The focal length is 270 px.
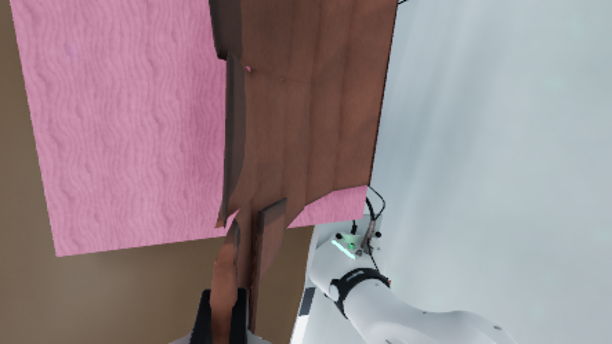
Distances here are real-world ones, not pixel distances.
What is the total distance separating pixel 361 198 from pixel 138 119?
0.355m

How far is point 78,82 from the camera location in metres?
0.240

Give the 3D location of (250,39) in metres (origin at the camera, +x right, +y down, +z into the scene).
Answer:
(-0.037, -0.082, 0.161)

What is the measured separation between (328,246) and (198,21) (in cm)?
59.1

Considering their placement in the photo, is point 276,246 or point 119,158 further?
point 119,158

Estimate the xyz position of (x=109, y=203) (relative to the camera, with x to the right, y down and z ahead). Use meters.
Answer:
(-0.242, 0.039, 0.286)

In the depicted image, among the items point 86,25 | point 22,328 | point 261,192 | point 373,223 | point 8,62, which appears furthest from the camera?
point 373,223

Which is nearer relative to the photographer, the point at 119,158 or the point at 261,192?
the point at 261,192

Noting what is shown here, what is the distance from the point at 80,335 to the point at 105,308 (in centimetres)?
6.2

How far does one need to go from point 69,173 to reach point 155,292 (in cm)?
29.0

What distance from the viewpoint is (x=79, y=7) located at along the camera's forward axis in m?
0.226

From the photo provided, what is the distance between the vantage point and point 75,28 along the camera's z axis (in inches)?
8.98

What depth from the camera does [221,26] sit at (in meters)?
0.129

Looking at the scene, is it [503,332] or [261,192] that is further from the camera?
[503,332]

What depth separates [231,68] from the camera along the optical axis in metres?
0.131

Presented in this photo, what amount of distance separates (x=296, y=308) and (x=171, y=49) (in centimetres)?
57.3

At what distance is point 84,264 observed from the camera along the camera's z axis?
0.377 meters

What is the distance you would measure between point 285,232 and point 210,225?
0.214 m

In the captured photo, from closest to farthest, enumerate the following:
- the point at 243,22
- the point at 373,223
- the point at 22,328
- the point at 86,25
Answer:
the point at 243,22 < the point at 86,25 < the point at 22,328 < the point at 373,223

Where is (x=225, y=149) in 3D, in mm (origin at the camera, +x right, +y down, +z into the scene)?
(-41, -11, 126)

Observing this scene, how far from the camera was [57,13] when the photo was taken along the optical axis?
218mm

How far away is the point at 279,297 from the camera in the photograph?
0.589 metres

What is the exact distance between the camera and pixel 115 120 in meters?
0.267
